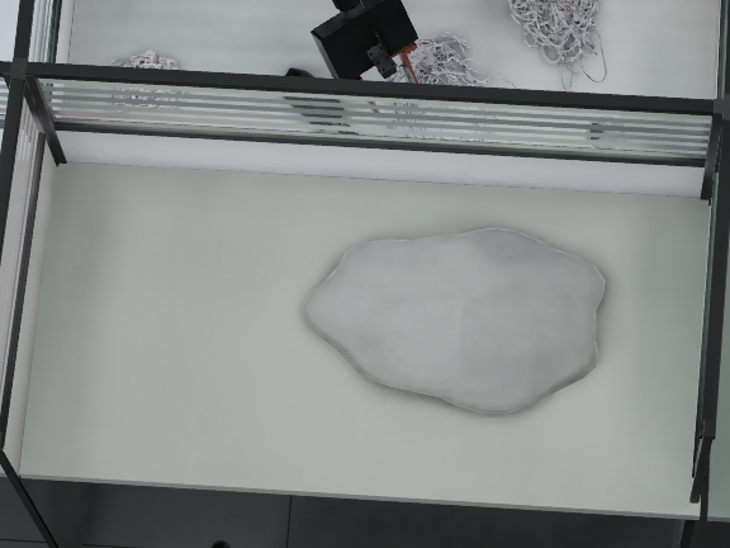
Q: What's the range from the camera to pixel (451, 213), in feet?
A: 15.2
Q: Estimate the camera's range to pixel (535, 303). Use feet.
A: 14.8
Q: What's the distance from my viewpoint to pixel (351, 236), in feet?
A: 15.2
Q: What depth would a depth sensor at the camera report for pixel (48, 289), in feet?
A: 15.2
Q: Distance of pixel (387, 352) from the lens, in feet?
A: 14.8
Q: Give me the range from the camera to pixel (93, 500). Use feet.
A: 17.3
